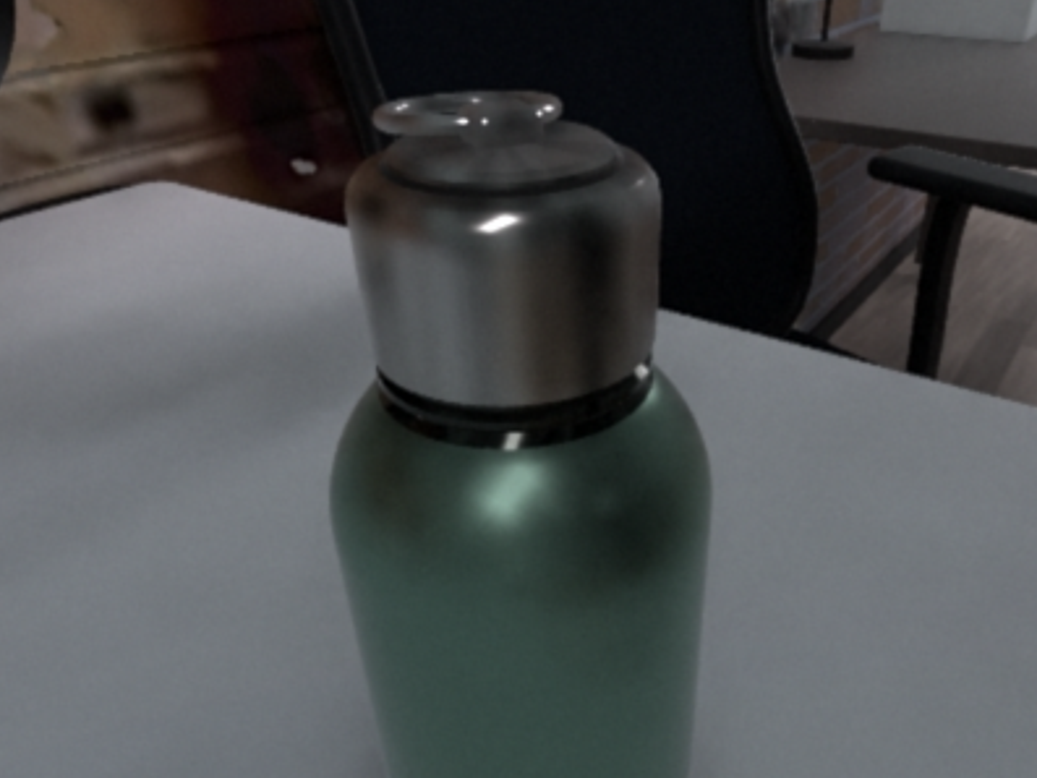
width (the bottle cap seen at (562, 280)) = 4 cm.
